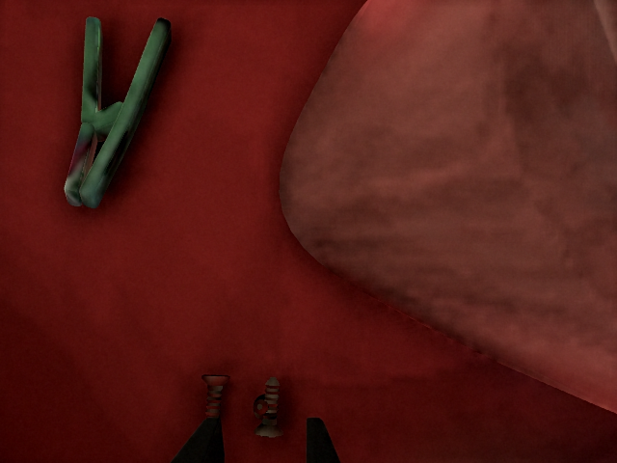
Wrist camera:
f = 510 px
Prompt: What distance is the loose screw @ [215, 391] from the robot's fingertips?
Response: 3.4 cm

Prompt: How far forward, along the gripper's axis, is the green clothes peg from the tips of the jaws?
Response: 5.6 cm

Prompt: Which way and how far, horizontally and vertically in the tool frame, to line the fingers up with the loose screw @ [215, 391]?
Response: left 1.6 cm, then down 1.3 cm

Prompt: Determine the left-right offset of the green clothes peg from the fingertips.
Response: left 5.3 cm

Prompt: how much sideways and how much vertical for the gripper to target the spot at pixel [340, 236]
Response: right 1.6 cm, then up 4.1 cm

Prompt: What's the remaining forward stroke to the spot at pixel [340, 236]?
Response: 1.6 cm

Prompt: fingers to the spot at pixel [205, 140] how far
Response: 9.3 cm

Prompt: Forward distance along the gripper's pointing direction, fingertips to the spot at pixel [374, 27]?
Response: 3.6 cm

